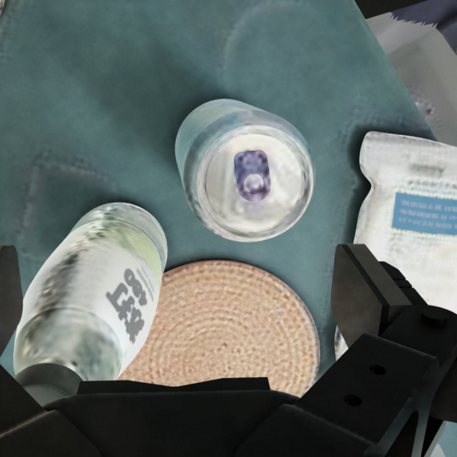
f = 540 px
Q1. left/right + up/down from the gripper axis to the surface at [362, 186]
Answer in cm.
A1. Right 12.5 centimeters and down 4.6 centimeters.

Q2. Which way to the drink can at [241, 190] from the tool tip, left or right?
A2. Right.

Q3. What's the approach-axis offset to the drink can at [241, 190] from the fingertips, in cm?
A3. ~10.4 centimeters.

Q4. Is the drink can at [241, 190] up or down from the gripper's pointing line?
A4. Down.

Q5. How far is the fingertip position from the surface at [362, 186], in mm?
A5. ~259 millimeters.

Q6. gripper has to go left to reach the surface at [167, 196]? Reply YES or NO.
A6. YES.

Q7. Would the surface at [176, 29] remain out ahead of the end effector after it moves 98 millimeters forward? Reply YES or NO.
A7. YES.

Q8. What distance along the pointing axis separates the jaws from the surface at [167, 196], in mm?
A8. ~219 millimeters.

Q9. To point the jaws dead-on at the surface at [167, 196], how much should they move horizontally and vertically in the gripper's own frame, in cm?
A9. Left 1.3 centimeters and down 4.9 centimeters.

